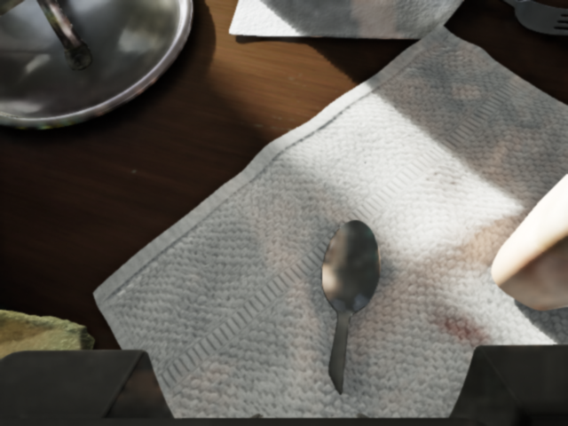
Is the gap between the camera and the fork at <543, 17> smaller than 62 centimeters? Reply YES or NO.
YES
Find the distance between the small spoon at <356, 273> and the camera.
21.5 centimeters
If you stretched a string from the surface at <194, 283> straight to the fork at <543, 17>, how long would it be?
29.6 centimeters
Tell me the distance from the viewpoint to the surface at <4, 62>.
30.2 centimeters
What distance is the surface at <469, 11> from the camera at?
29.6 centimeters
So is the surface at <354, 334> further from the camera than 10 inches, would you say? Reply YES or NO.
NO
